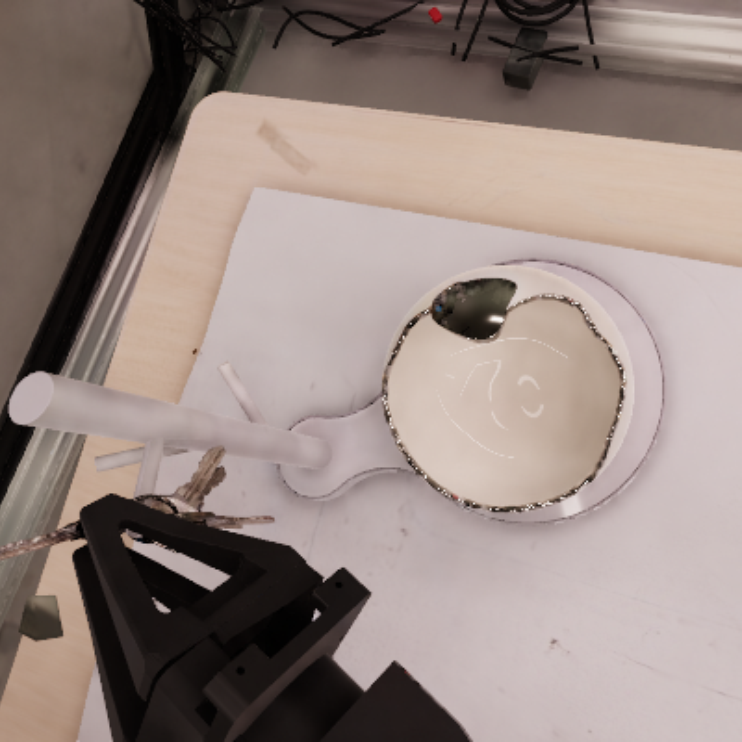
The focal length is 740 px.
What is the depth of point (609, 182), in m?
0.502
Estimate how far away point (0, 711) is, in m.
0.562
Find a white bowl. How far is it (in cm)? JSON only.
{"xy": [520, 390], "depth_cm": 45.6}
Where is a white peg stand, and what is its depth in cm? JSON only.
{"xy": [43, 401], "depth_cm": 26.2}
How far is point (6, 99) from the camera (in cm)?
148.0
